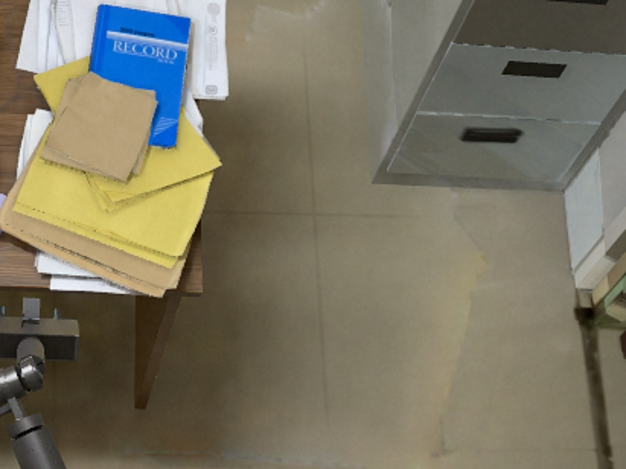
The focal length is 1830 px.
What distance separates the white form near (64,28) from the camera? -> 11.4 feet
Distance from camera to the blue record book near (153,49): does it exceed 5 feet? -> yes
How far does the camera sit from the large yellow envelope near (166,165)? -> 11.1 feet
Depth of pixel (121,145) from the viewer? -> 11.1 feet
